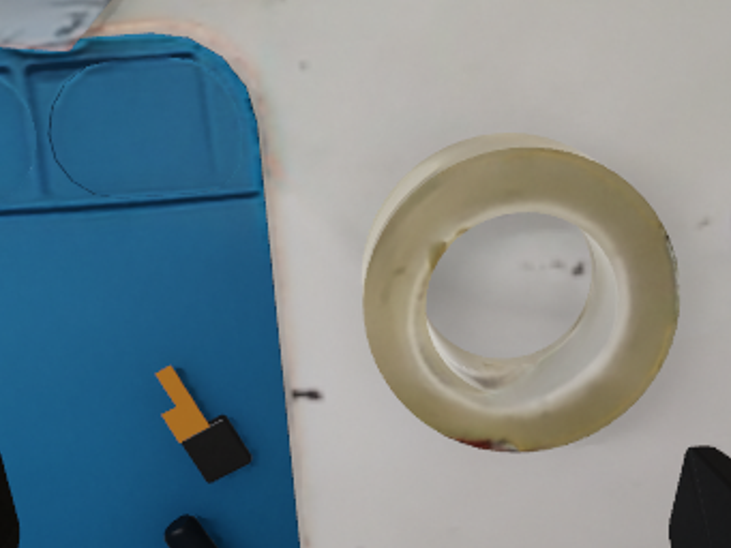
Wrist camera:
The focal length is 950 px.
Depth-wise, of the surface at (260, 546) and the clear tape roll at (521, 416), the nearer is the clear tape roll at (521, 416).
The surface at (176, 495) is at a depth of 8.7 inches.
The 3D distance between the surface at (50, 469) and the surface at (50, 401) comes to 0.7 inches.
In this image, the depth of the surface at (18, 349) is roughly 8.3 inches.
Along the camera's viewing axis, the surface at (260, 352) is 8.3 inches out.
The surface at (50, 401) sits 8.4 inches from the camera.
